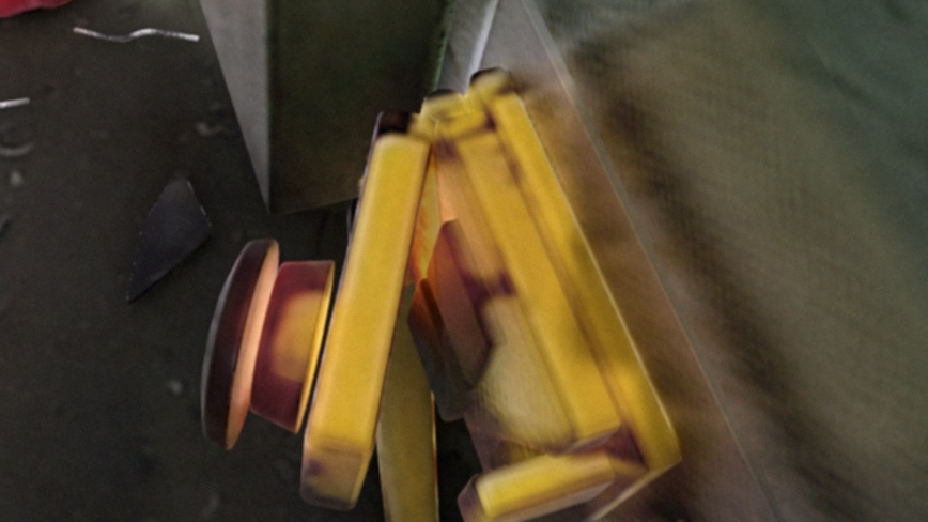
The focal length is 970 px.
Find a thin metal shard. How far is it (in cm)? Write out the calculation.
Pixel: (174, 230)
Edge pixels: (131, 303), (197, 199)
Size in pixels = √((197 − 131)² + (303 − 199)²) = 123 px
Actual size ≈ 3.4 cm
Distance = focal length × actual size ÷ size in pixels = 970 × 3.4 ÷ 123 = 26.8 cm
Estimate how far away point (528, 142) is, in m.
0.15
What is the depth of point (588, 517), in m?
0.15
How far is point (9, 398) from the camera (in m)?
0.23
